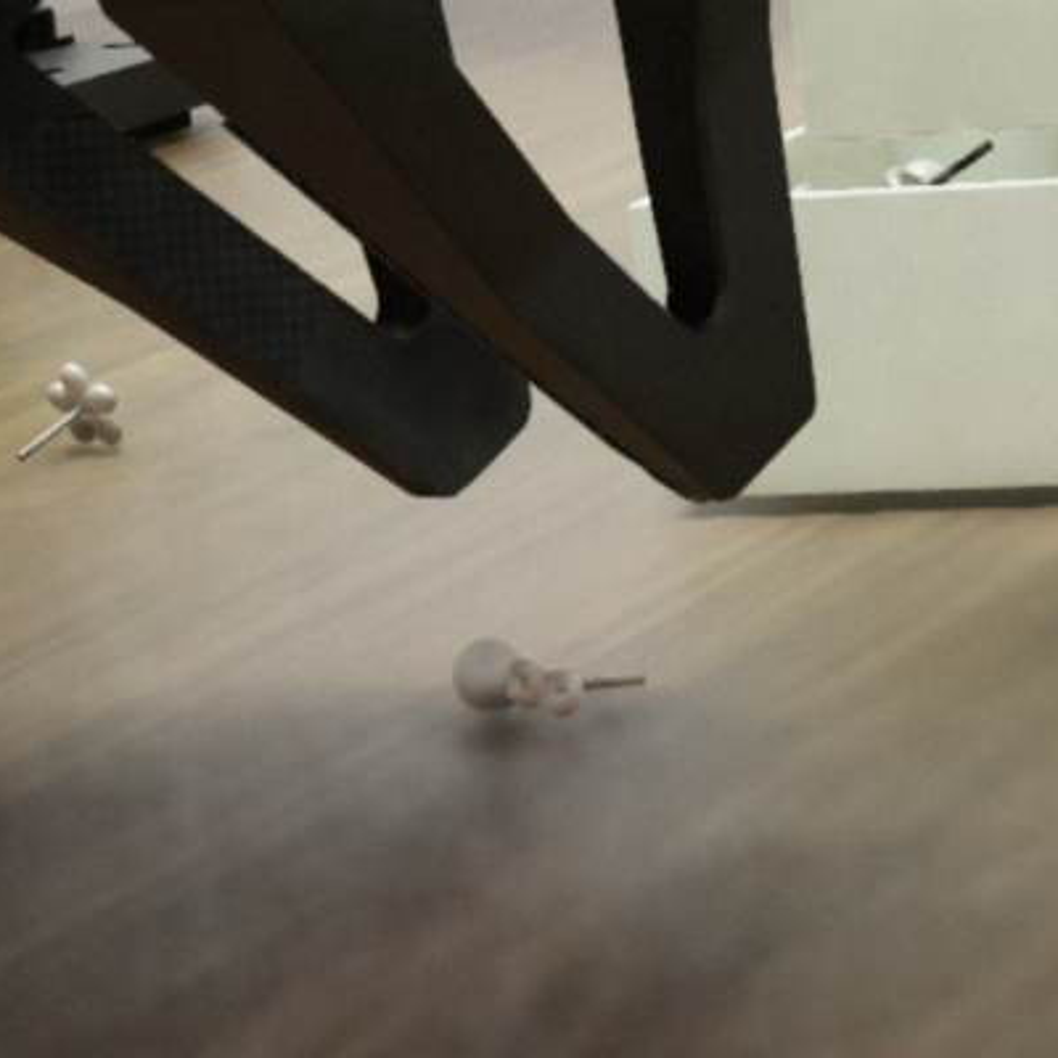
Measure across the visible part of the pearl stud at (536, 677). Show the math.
Real size ~ 1.7 cm
Opposite edges: (452, 674), (644, 681)
Size in pixels = sqrt((644 - 452)**2 + (681 - 674)**2) = 192 px
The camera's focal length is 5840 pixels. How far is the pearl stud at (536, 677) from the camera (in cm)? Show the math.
Depth = focal length * real size / size in pixels = 5840 * 1.7 / 192 = 51.7 cm
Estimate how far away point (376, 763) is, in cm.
50.6
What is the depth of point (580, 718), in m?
0.514
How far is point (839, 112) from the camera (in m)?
0.583
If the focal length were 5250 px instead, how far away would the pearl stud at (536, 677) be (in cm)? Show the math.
Depth = focal length * real size / size in pixels = 5250 * 1.7 / 192 = 46.5 cm
